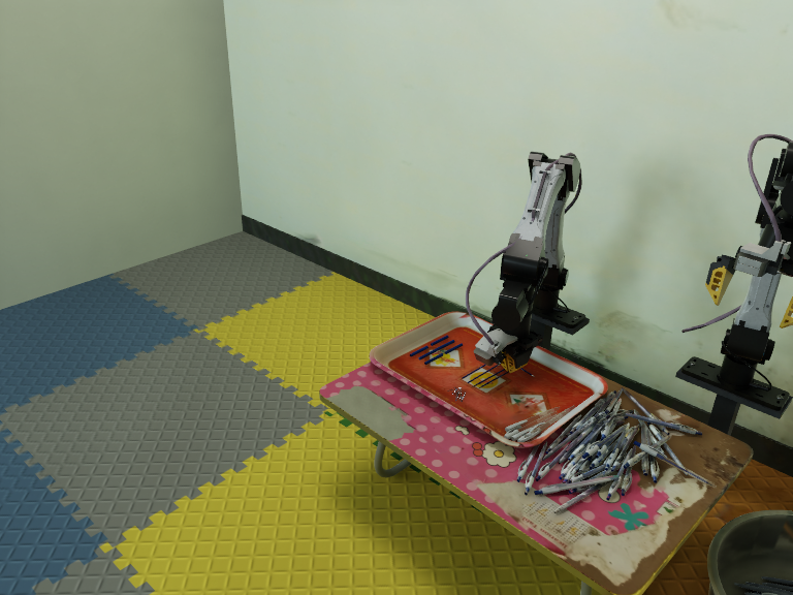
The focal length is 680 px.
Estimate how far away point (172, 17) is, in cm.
231.0
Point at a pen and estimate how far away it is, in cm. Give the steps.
Position in the image: (583, 483)
Opposite edges: (533, 492), (618, 475)
Apparent size = sqrt((618 - 533)^2 + (492 - 475)^2) = 87 px
Physical size: about 15.0 cm
Depth = focal length * physical size / apparent size = 680 * 15.0 / 87 = 117.2 cm
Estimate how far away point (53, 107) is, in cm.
212.2
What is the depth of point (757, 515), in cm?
134.1
